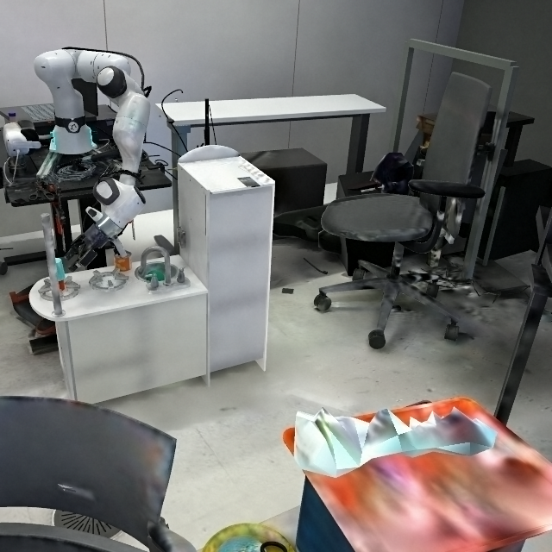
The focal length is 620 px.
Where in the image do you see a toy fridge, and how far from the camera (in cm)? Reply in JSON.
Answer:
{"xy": [215, 152], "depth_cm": 233.0}

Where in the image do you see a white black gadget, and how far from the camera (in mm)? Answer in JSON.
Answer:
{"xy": [16, 137], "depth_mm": 2333}

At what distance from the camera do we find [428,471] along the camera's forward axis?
1.002m

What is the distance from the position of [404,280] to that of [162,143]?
1.730 meters

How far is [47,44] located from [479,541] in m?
3.143

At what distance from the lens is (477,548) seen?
0.863m

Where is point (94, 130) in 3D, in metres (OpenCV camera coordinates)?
(-0.816, -0.654, 2.798)

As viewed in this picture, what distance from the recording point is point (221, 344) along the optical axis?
2405 mm

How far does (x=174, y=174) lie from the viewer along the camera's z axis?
313.3 cm

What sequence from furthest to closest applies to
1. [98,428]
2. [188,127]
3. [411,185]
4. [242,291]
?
1. [188,127]
2. [411,185]
3. [242,291]
4. [98,428]

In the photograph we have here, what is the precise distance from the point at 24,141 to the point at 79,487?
1581 mm

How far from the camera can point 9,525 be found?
1321 mm

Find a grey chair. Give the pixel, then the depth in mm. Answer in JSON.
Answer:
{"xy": [455, 172], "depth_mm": 2640}

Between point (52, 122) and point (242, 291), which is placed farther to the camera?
point (52, 122)

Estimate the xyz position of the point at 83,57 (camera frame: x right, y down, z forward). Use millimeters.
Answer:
(-706, -801, 2279)

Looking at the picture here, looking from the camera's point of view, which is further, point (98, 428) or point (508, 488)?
point (98, 428)

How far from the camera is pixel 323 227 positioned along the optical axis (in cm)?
274.3

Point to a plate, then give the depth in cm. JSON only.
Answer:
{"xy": [211, 545], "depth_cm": 116.1}

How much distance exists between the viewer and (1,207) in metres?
3.430

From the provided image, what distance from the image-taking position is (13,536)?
129.3 centimetres

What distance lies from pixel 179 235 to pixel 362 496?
1569 millimetres

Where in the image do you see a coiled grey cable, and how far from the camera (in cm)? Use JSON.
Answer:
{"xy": [89, 172], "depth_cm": 241.6}
